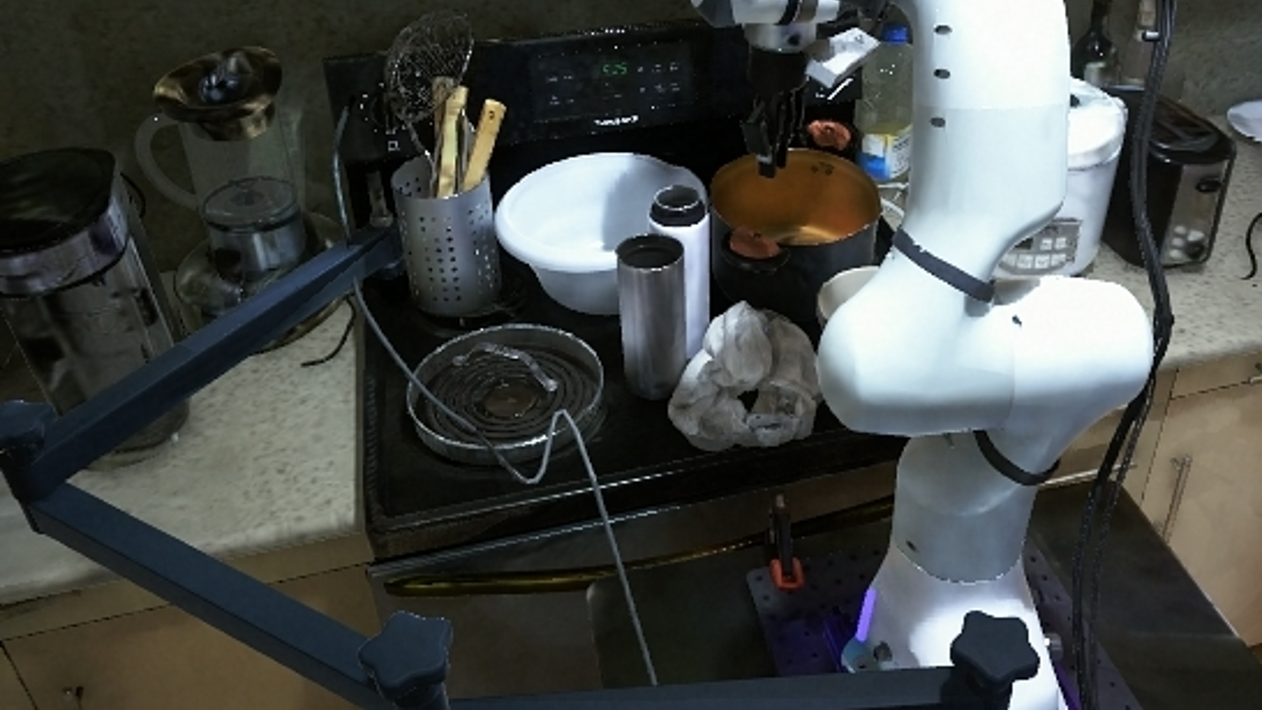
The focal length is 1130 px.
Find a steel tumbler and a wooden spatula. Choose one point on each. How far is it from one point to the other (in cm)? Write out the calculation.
Steel tumbler: at (664, 345), depth ~ 131.6 cm
Wooden spatula: at (477, 165), depth ~ 140.4 cm
Gap in the image plane ~ 32.2 cm
Depth gap = 140.4 - 131.6 = 8.8 cm
Total distance = sqrt(gap in the image plane**2 + depth gap**2) = sqrt(32.2**2 + 8.8**2) = 33.4 cm
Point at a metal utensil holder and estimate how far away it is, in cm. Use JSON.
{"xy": [419, 269], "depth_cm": 144.1}
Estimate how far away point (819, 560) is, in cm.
115.6
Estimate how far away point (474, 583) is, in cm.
119.9
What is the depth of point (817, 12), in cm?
121.8
